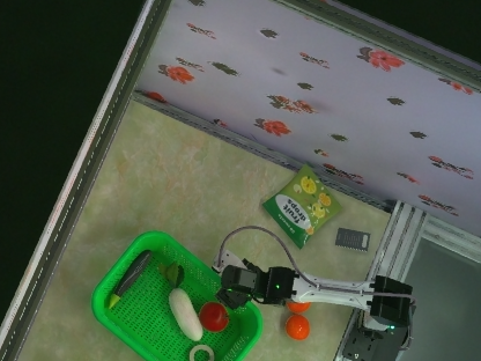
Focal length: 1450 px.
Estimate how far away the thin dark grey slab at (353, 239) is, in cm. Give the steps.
Actual size ≈ 8.1 cm
Edge pixels: (336, 236), (368, 242)
Apparent size = √((368 − 336)² + (242 − 236)²) = 33 px
Depth = focal length × actual size / apparent size = 1450 × 8.1 / 33 = 355.9 cm
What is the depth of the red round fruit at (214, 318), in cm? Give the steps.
Actual size ≈ 7.4 cm
Edge pixels: (202, 306), (224, 328)
Apparent size = √((224 − 202)² + (328 − 306)²) = 31 px
Depth = focal length × actual size / apparent size = 1450 × 7.4 / 31 = 346.1 cm
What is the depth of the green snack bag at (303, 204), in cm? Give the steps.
Actual size ≈ 15.1 cm
Edge pixels: (281, 226), (324, 186)
Apparent size = √((324 − 281)² + (226 − 186)²) = 59 px
Depth = focal length × actual size / apparent size = 1450 × 15.1 / 59 = 371.1 cm
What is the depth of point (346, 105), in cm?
312.8
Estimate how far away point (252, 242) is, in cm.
356.0
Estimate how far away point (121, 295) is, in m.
3.488
